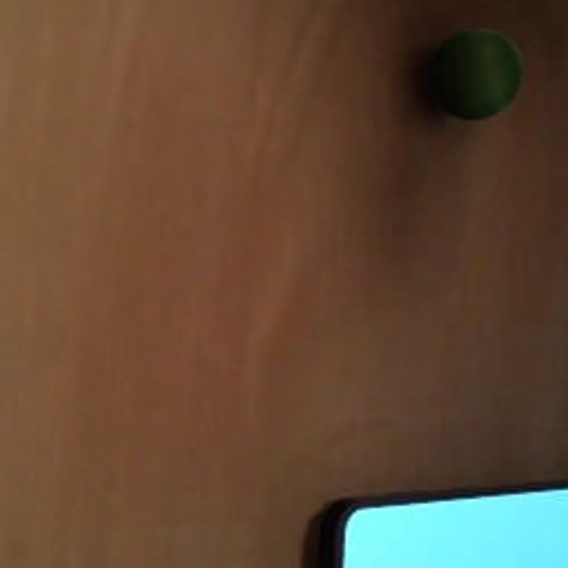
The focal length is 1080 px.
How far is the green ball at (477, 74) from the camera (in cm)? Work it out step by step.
Actual span ≈ 2.9 cm
Endpoints: (426, 74), (523, 74)
Span in the image = 523 - 426 = 97 px
Distance = focal length · actual span / span in the image = 1080 · 2.9 / 97 = 32.3 cm
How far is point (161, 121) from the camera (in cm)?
26.8
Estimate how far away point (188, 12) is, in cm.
27.5
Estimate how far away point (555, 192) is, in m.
0.381
